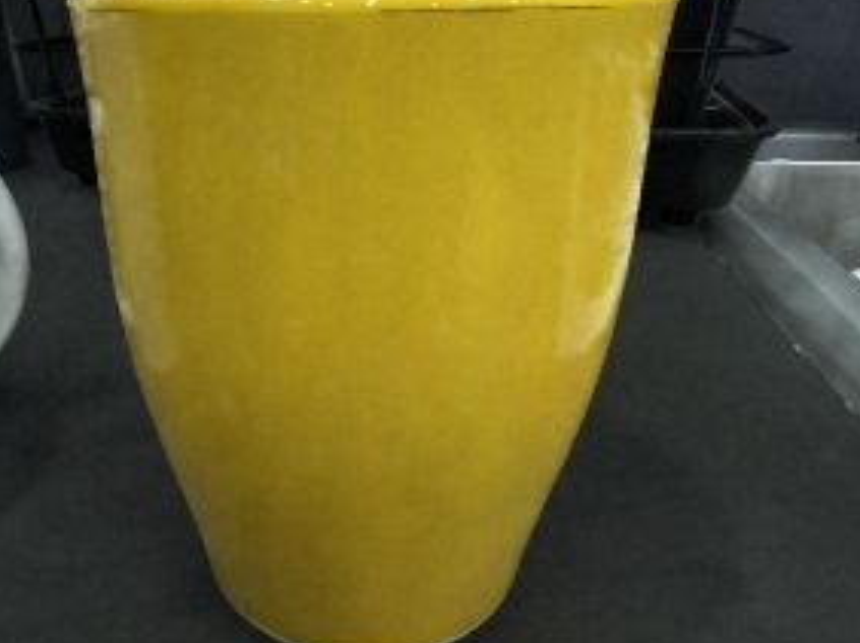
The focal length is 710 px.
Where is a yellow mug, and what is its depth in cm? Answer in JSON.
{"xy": [269, 181], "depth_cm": 7.8}
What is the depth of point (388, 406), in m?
0.088
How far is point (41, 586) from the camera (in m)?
0.140
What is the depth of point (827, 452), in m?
0.177
